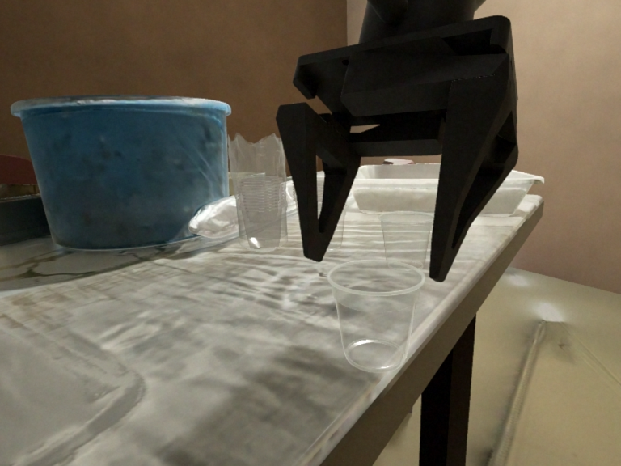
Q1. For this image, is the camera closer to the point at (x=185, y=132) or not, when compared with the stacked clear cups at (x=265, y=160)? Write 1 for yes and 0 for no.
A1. 0

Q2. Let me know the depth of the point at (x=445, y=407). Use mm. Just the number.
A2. 634

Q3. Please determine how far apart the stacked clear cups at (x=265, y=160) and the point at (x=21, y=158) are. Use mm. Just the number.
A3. 1305

